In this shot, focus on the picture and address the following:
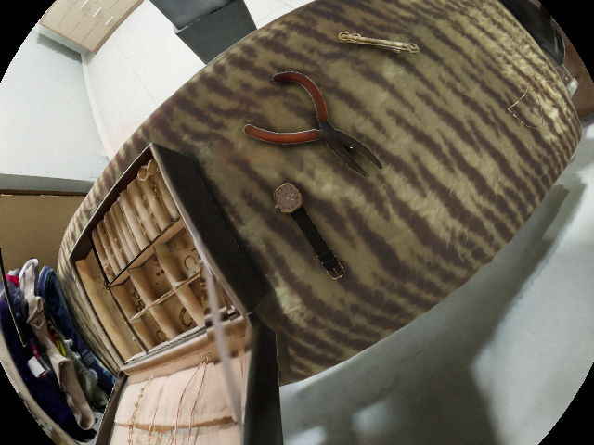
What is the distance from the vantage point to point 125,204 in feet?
0.51

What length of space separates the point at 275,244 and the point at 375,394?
9.85 inches

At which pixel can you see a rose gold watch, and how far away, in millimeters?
(293, 199), 177 millimeters

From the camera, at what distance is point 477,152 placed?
151 mm

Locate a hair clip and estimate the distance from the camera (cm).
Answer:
(365,41), 15.5 cm

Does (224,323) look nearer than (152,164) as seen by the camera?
Yes

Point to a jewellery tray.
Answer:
(152, 224)

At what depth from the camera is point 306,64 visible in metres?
0.17

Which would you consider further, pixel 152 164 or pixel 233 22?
pixel 233 22

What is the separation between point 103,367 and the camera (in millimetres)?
225

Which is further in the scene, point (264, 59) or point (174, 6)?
point (174, 6)

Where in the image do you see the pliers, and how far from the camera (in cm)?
[325, 135], 16.9 cm

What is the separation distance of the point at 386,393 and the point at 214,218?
0.29 m

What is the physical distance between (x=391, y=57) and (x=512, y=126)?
14.4 cm

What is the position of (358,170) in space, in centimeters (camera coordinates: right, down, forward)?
(4.8, -4.1, 16.8)

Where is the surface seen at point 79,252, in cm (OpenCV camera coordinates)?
(-25.4, 3.5, 17.5)

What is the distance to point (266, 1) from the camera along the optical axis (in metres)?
0.98

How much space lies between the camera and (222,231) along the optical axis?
176mm

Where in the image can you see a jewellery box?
[239,389]

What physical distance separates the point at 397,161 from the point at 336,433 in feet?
1.07

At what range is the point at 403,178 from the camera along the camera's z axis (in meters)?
0.17

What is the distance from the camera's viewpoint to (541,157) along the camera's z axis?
0.13 meters
